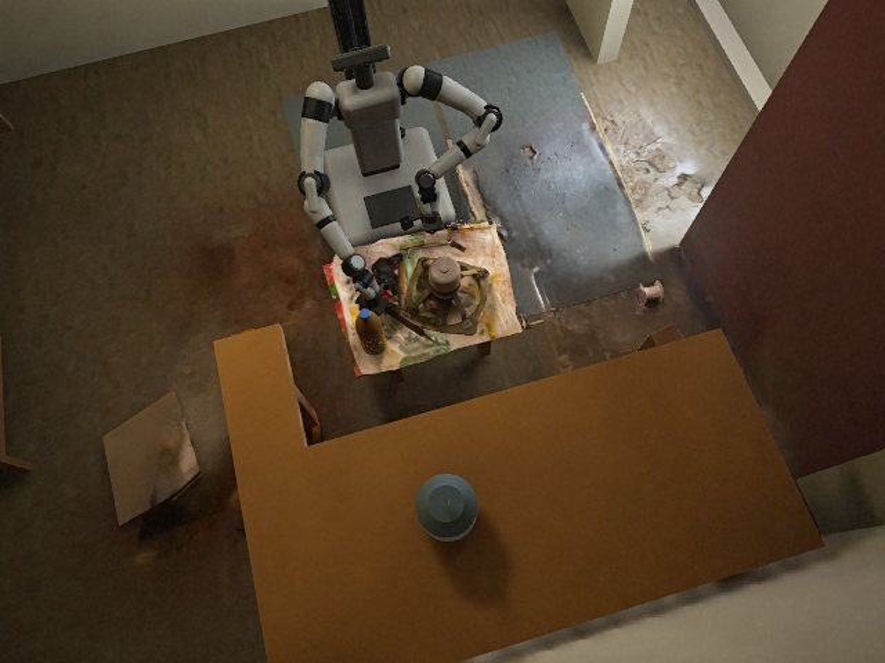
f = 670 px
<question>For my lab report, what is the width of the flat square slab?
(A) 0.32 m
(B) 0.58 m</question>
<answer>(A)</answer>
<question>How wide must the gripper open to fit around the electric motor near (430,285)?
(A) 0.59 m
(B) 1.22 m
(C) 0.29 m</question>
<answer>(C)</answer>
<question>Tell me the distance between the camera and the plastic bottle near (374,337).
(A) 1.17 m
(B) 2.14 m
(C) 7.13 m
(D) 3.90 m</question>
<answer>(B)</answer>
